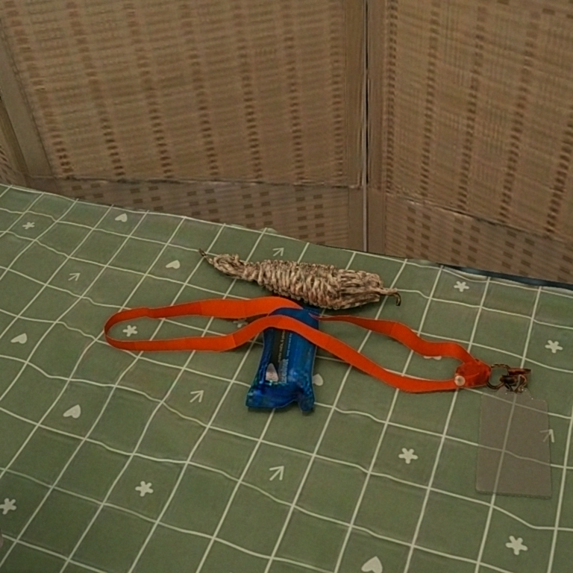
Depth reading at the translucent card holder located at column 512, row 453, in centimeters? Roughly 59.3 centimetres
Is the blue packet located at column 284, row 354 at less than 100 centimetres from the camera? Yes
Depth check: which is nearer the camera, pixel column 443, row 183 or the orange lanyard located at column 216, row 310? The orange lanyard located at column 216, row 310
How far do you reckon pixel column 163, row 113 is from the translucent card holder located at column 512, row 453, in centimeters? Roughly 57.3 centimetres
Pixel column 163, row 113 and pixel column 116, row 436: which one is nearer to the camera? Pixel column 116, row 436
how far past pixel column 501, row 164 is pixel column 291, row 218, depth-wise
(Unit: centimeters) Roughly 20.5 centimetres
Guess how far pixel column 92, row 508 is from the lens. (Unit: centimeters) Roughly 59.3 centimetres
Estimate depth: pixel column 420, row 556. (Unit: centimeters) Roughly 54.3 centimetres
